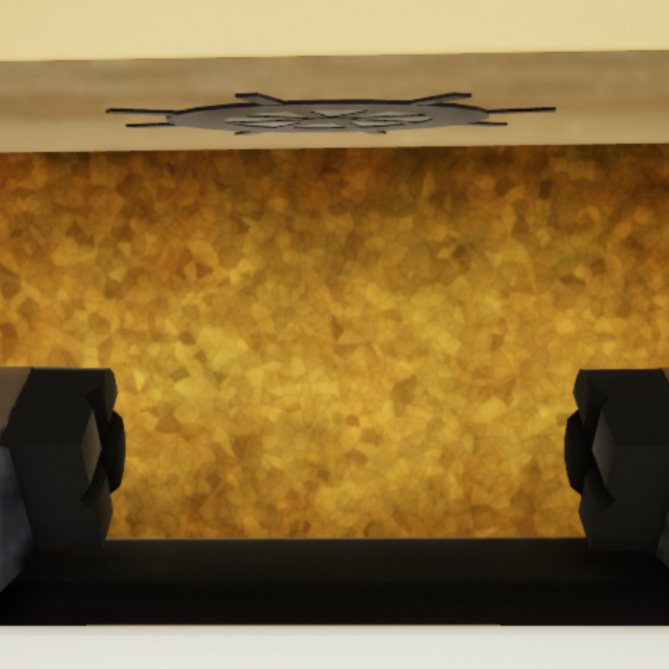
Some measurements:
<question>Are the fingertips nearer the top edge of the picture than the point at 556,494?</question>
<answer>Yes.</answer>
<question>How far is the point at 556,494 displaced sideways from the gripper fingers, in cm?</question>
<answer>I'd say 6.2 cm right.</answer>
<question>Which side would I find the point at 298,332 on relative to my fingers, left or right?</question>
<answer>I'm going with left.</answer>
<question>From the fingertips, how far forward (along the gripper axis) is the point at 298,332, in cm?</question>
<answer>10.9 cm from the fingertips.</answer>
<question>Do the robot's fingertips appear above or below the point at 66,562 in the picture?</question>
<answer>In the picture, the robot's fingertips are above the point at 66,562.</answer>
